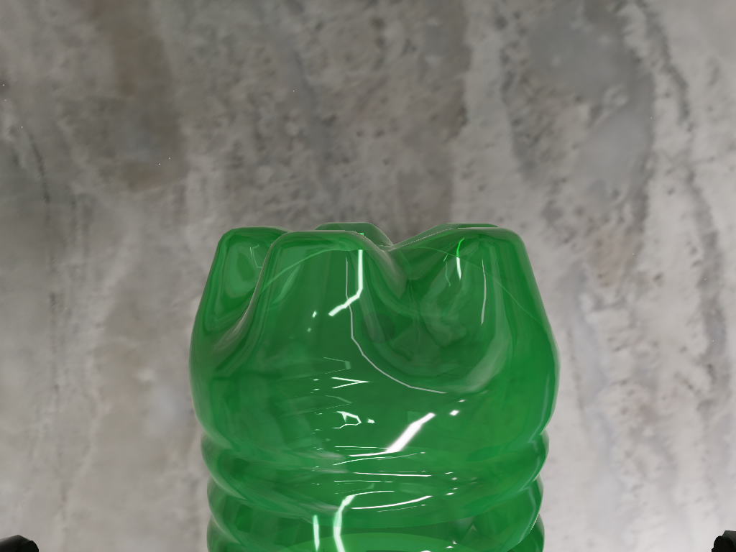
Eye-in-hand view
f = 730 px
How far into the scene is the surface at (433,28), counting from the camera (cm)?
Roughly 15.8 cm.
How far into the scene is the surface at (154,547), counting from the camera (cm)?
Roughly 17.1 cm.
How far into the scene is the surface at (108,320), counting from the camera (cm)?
Roughly 16.6 cm.
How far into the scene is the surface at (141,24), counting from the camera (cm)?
Roughly 16.0 cm.
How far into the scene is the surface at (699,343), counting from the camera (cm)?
Roughly 16.2 cm.
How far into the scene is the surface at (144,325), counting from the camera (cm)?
Roughly 16.6 cm.
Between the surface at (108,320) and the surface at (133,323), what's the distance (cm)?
Roughly 0.6 cm.
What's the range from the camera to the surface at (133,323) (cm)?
Roughly 16.6 cm.
